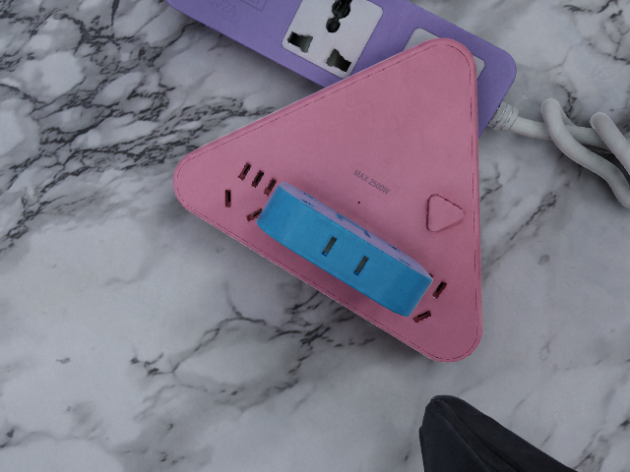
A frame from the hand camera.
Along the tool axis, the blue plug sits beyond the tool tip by nine centimetres.
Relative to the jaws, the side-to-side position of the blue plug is four centimetres to the right.
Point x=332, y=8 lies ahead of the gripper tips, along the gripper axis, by twenty-one centimetres.
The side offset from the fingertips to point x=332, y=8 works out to five centimetres to the right.
